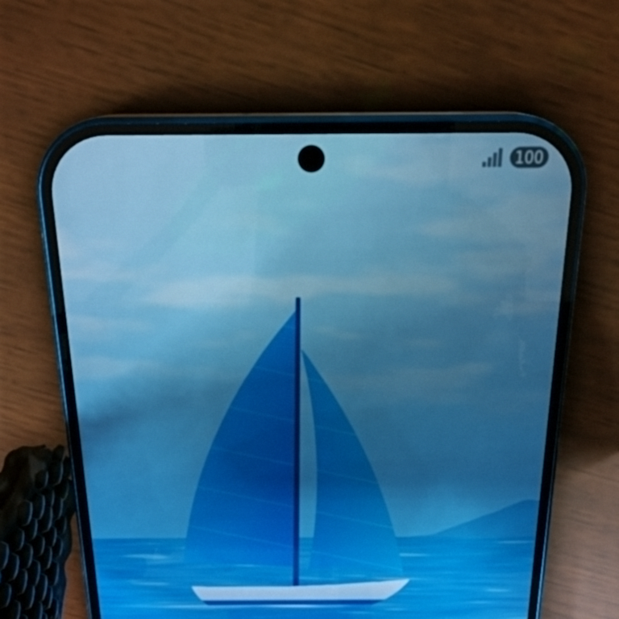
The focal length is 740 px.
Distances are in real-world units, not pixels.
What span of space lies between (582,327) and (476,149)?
37 mm

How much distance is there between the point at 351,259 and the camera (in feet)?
0.34

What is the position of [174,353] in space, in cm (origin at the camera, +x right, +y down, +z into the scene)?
(-2.0, 0.6, 10.8)

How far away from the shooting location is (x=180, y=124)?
0.10 metres

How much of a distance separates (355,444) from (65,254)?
0.05 m

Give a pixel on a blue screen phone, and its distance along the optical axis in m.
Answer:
(232, 437), 0.112 m

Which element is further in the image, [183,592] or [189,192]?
[183,592]

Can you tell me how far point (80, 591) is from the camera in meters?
0.13

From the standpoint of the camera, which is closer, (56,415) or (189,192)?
(189,192)

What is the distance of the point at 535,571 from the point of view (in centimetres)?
12.0

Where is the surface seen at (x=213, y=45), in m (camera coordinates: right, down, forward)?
(-0.014, -0.037, 0.105)

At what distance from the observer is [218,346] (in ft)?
0.35

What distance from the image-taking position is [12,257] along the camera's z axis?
11.4cm

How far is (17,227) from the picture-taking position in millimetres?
113

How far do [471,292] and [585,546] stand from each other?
0.06 metres

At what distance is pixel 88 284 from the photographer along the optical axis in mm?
105
